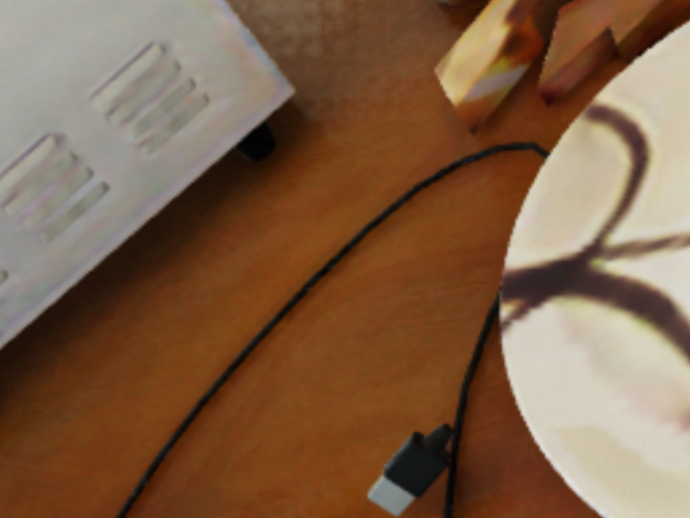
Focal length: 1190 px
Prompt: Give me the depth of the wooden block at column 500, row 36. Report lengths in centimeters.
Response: 47.2

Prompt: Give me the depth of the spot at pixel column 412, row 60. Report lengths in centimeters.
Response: 52.3

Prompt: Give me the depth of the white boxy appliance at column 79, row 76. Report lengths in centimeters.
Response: 45.7

